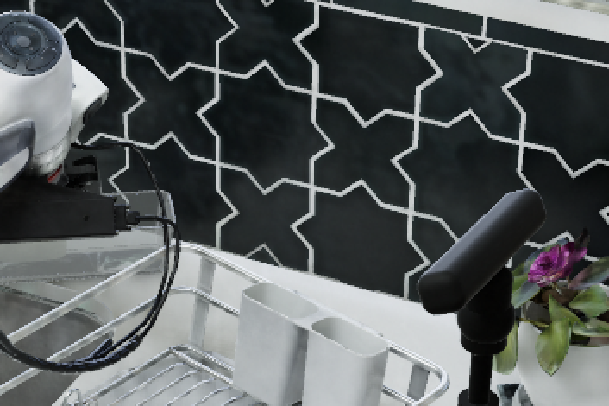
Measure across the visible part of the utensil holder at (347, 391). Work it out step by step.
Actual size ≈ 15.0 cm
Edge pixels: (238, 327), (381, 398)
Apparent size = √((381 − 238)² + (398 − 327)²) = 160 px
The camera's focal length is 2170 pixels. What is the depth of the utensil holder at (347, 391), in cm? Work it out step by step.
Depth = focal length × actual size ÷ apparent size = 2170 × 15.0 ÷ 160 = 203.4 cm
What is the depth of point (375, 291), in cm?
222.5
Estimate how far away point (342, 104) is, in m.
2.121
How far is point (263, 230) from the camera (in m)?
2.248
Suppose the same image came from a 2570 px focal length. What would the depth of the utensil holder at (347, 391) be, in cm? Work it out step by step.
Depth = focal length × actual size ÷ apparent size = 2570 × 15.0 ÷ 160 = 240.9 cm
